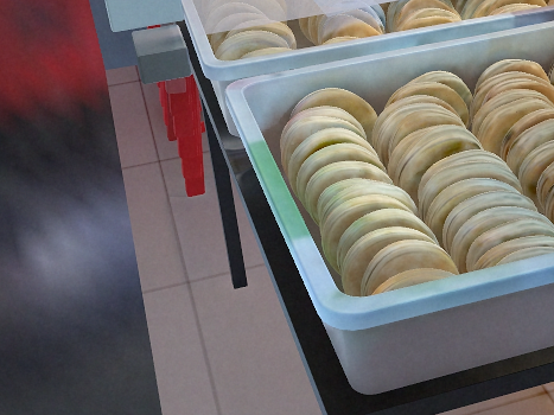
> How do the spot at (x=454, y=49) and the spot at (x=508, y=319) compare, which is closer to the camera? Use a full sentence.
Out of the spot at (x=454, y=49) and the spot at (x=508, y=319), closest to the camera is the spot at (x=508, y=319).
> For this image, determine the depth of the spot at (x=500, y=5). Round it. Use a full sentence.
The z-distance from the camera to the spot at (x=500, y=5) is 111cm.
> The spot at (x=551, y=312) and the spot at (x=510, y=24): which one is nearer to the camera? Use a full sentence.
Between the spot at (x=551, y=312) and the spot at (x=510, y=24), the lens is nearest to the spot at (x=551, y=312).
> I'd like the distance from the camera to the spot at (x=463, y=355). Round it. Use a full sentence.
The spot at (x=463, y=355) has a depth from the camera of 67cm.
